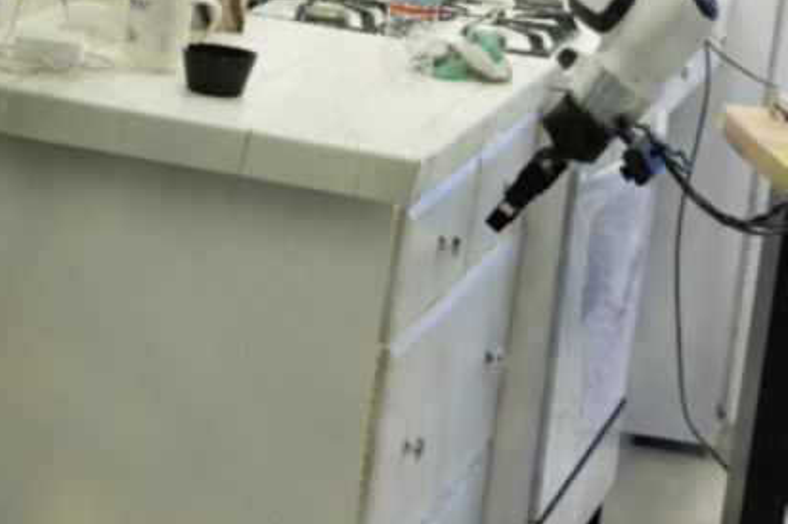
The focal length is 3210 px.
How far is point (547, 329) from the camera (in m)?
4.26
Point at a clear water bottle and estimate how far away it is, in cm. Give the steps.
Pixel: (415, 8)
Opposite edges: (387, 3), (439, 10)
Size in pixels = √((439 − 387)² + (10 − 3)²) = 52 px
Physical size ≈ 6.3 cm
Distance from the camera = focal length × physical size / size in pixels = 3210 × 6.3 / 52 = 388.9 cm
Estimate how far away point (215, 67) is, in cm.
364.0
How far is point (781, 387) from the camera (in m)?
3.98
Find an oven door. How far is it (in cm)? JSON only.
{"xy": [582, 272], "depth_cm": 437.2}
